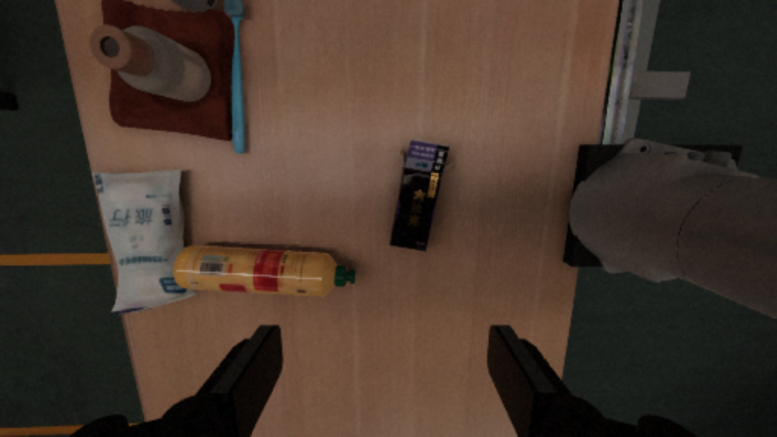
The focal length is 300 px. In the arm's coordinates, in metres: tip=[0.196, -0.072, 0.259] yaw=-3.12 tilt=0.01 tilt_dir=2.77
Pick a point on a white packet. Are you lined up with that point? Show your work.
White packet: pixel (134, 228)
Spot straight below the gripper: (384, 206)
Gap right in the image ~ -0.329 m
Gap up in the image ~ -0.022 m
Image right, in the arm's axes = (cos(yaw), sin(yaw)) = (cos(-3.12), sin(-3.12)) = (-1.000, -0.022)
Image up, in the arm's axes = (-sin(yaw), cos(yaw)) = (0.022, -1.000)
Move = gap right * image right + gap up * image up = -0.329 * (-1.000, -0.022) + (-0.022) * (0.022, -1.000) = (0.329, 0.029) m
Target = tip + move = (0.196, -0.072) + (0.329, 0.029) = (0.525, -0.043) m
Length of the move = sqrt(0.329**2 + 0.029**2) = 0.330 m
Lined up (within 0.02 m)? 0.330 >= 0.02, so no
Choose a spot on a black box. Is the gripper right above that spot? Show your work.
Black box: pixel (408, 211)
Spot straight below the gripper: (384, 206)
Gap right in the image ~ 0.032 m
Gap up in the image ~ -0.001 m
Image right, in the arm's axes = (cos(yaw), sin(yaw)) = (cos(-3.12), sin(-3.12)) = (-1.000, -0.022)
Image up, in the arm's axes = (-sin(yaw), cos(yaw)) = (0.022, -1.000)
Move = gap right * image right + gap up * image up = 0.032 * (-1.000, -0.022) + (-0.001) * (0.022, -1.000) = (-0.032, 0.000) m
Target = tip + move = (0.196, -0.072) + (-0.032, 0.000) = (0.164, -0.072) m
Length of the move = sqrt((-0.032)**2 + 0.000**2) = 0.032 m
Lined up (within 0.02 m)? 0.032 >= 0.02, so no
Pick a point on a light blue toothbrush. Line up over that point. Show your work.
Light blue toothbrush: pixel (237, 116)
Spot straight below the gripper: (384, 206)
Gap right in the image ~ -0.191 m
Gap up in the image ~ 0.121 m
Image right, in the arm's axes = (cos(yaw), sin(yaw)) = (cos(-3.12), sin(-3.12)) = (-1.000, -0.022)
Image up, in the arm's axes = (-sin(yaw), cos(yaw)) = (0.022, -1.000)
Move = gap right * image right + gap up * image up = -0.191 * (-1.000, -0.022) + 0.121 * (0.022, -1.000) = (0.194, -0.117) m
Target = tip + move = (0.196, -0.072) + (0.194, -0.117) = (0.390, -0.189) m
Length of the move = sqrt(0.194**2 + (-0.117)**2) = 0.227 m
Lined up before the move (within 0.02 m)? 0.227 >= 0.02, so no
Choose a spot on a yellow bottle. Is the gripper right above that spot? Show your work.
Yellow bottle: pixel (205, 269)
Spot straight below the gripper: (384, 206)
Gap right in the image ~ -0.230 m
Gap up in the image ~ -0.071 m
Image right, in the arm's axes = (cos(yaw), sin(yaw)) = (cos(-3.12), sin(-3.12)) = (-1.000, -0.022)
Image up, in the arm's axes = (-sin(yaw), cos(yaw)) = (0.022, -1.000)
Move = gap right * image right + gap up * image up = -0.230 * (-1.000, -0.022) + (-0.071) * (0.022, -1.000) = (0.228, 0.076) m
Target = tip + move = (0.196, -0.072) + (0.228, 0.076) = (0.424, 0.004) m
Length of the move = sqrt(0.228**2 + 0.076**2) = 0.240 m
Lined up (within 0.02 m)? 0.240 >= 0.02, so no
